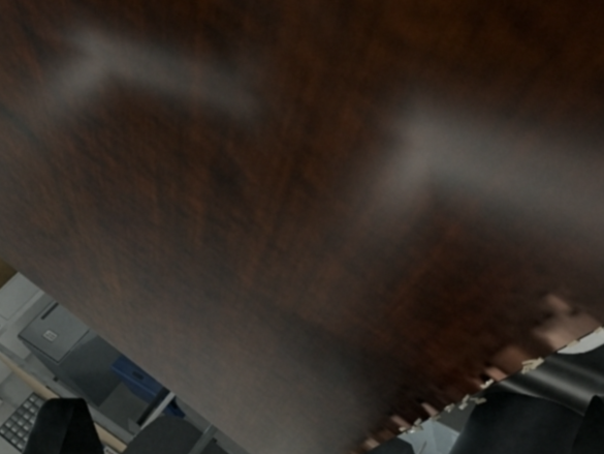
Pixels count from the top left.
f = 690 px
How far is the spot at pixel (33, 189) displaced sideways from the gripper fingers?
a) 7.1 cm to the right b) 7.1 cm to the left
b
How much farther forward along the tool axis is the spot at pixel (33, 189) than the fingertips?
a) 3.2 cm b) 4.9 cm
b
